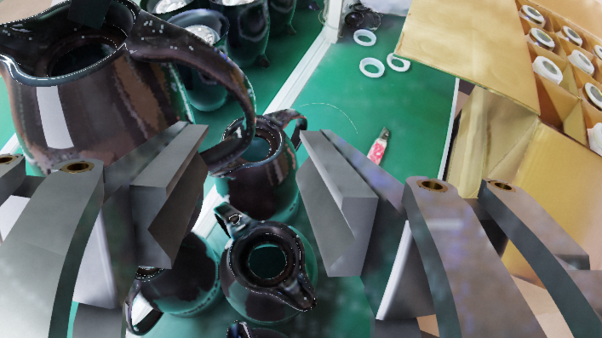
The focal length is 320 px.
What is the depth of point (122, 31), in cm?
16.4
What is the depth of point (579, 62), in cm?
37.0
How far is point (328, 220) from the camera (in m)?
0.08
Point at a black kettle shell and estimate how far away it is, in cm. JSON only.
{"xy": [273, 299], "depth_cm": 29.3}
